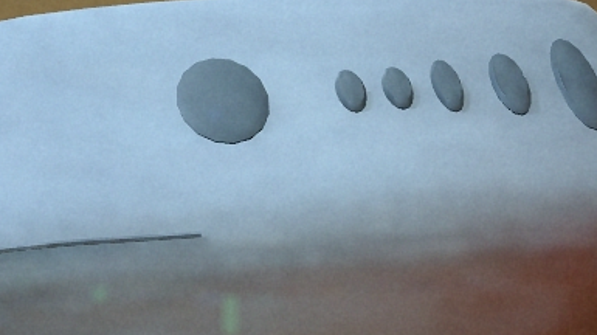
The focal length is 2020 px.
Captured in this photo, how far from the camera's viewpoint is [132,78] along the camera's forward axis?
0.862 ft

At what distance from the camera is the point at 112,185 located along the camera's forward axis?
0.818 feet

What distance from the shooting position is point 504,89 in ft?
0.877

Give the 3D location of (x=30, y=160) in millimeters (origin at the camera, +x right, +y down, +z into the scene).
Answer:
(-33, -1, 251)

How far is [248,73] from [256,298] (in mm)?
32

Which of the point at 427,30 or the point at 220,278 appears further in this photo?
the point at 427,30

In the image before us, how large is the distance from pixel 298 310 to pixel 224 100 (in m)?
0.029

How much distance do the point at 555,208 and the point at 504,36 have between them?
0.102ft

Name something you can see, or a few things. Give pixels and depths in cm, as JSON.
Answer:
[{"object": "white remote control", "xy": [476, 188], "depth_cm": 25.5}]

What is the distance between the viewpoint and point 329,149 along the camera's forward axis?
0.842 ft

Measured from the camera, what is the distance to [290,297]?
0.826 feet

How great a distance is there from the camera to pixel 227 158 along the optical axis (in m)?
0.254

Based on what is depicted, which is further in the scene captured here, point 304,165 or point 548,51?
point 548,51

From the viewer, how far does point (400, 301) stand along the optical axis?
25.7cm

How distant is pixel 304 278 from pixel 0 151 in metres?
0.041

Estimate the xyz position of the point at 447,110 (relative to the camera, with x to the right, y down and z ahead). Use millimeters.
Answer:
(19, -7, 264)

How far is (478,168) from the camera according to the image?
0.845 feet
